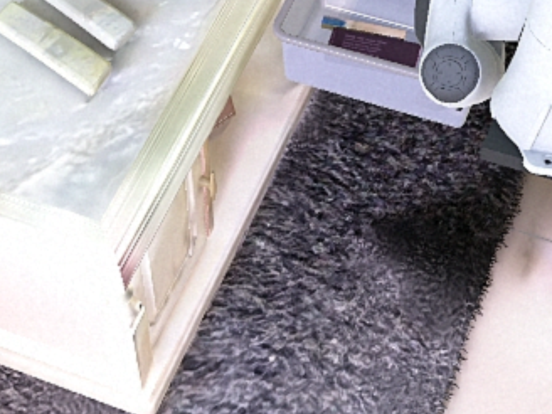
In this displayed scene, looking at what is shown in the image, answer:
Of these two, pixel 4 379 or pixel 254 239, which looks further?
pixel 254 239

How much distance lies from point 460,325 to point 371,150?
1.105 feet

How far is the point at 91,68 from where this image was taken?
1427 mm

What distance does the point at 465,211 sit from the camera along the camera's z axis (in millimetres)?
1865

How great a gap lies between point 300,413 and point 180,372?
6.91 inches

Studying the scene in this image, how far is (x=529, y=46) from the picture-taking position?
1294 millimetres

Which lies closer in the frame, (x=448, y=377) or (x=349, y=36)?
(x=448, y=377)

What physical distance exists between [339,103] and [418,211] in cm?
24.2

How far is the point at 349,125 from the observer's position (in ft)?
6.453

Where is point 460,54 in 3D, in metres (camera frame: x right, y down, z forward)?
(0.215, -0.178, 1.462)

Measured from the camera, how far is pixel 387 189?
6.203ft

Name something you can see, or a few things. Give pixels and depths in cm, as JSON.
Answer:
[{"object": "whitish-grey bar", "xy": [110, 19], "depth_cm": 147.4}, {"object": "yellowish bar", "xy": [31, 36], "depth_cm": 145.7}]

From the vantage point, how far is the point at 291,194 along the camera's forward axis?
188.1 centimetres

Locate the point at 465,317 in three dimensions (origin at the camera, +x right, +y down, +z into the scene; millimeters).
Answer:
(268, 157, 1757)

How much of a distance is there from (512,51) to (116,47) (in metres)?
0.832

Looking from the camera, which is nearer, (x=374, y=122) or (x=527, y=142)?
(x=527, y=142)

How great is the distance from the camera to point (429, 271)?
1.799m

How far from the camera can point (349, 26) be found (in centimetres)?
196.1
